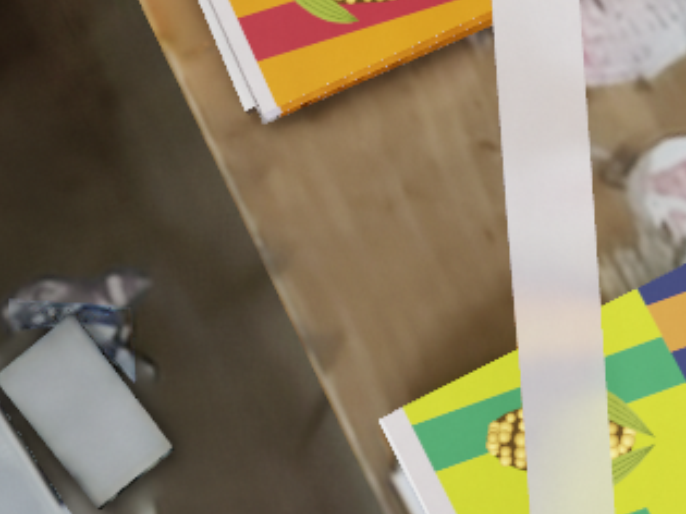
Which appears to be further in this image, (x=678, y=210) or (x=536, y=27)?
(x=678, y=210)

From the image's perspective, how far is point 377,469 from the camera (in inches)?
59.74

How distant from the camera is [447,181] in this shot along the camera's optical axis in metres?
1.549

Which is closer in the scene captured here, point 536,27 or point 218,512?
point 536,27

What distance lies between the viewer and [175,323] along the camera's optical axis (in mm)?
2276

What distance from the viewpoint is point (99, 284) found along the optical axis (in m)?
2.289

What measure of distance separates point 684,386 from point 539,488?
438 mm

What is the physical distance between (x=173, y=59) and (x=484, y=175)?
0.205 meters

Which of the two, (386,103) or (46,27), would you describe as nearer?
(386,103)

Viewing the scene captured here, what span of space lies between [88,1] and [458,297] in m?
0.902

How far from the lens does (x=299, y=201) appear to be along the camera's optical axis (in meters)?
1.554

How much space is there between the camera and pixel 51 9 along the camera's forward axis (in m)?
2.345

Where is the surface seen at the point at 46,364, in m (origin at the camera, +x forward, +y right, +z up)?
(2.265, -0.261, -0.095)

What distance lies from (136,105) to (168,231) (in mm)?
121

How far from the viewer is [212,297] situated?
2.278 m

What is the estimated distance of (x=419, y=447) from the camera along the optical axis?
147.7cm

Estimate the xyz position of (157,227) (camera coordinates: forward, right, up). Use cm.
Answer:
(229.5, -16.5, 2.6)
